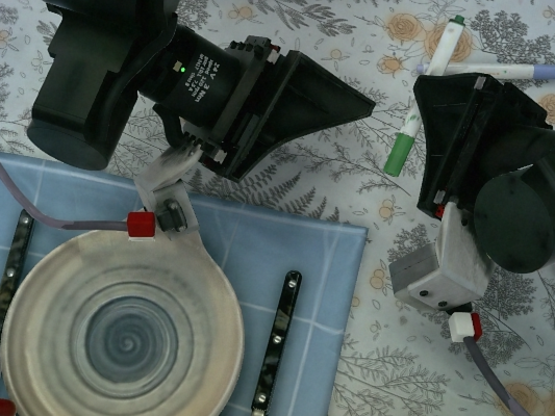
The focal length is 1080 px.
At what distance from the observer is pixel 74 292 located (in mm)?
861

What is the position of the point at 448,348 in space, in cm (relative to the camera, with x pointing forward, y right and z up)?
(84.8, 13.4, -11.1)

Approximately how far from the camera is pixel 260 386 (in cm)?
83.1

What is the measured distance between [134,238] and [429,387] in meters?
0.260

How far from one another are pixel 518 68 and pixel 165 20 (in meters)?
0.360

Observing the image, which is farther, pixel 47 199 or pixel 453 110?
pixel 47 199

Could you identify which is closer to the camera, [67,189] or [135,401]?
[135,401]

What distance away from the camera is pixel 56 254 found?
85.5cm

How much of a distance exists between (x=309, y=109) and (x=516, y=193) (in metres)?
0.221

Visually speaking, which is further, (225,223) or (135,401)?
(225,223)

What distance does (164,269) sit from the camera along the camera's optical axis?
86.3 centimetres

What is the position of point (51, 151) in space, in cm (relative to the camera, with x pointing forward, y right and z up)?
(72.8, -15.2, 3.8)

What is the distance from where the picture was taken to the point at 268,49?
746mm

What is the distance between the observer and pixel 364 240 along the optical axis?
2.875 feet

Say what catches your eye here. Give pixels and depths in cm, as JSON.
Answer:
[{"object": "white pen", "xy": [455, 33], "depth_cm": 78.9}, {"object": "green pen cap", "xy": [398, 162], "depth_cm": 78.3}]

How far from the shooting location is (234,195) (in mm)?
897

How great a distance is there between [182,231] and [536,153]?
0.259 meters

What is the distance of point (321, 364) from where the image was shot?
845 millimetres
